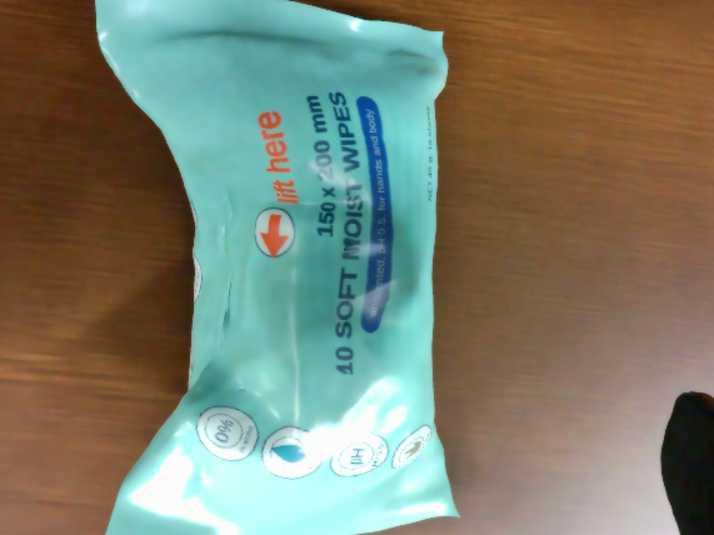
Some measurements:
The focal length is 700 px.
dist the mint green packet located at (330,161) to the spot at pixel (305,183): 6 mm
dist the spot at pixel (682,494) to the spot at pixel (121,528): 101 mm
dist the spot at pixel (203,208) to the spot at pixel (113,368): 53 mm
